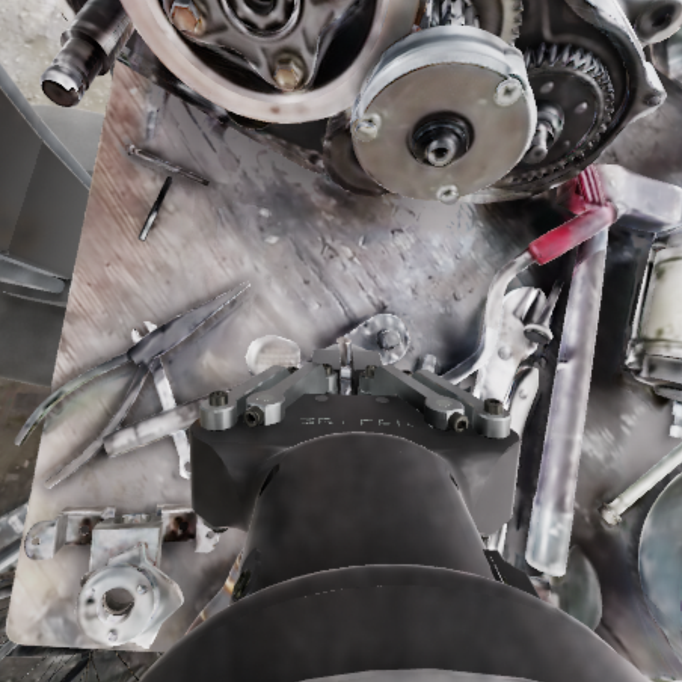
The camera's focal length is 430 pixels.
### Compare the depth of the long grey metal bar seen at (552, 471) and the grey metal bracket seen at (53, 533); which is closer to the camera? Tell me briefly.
The grey metal bracket sits closer.

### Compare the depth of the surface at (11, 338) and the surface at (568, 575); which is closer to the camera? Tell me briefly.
The surface at (568, 575) sits closer.

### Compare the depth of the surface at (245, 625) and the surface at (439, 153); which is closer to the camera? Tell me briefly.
The surface at (245, 625) sits closer.

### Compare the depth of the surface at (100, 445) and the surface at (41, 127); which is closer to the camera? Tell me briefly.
The surface at (100, 445) sits closer.

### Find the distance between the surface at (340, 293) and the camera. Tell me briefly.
Maybe 34.8cm.

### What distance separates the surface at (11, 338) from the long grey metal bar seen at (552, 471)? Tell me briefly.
Approximately 88.3cm.

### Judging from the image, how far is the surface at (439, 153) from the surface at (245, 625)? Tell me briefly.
The distance is about 16.9cm.

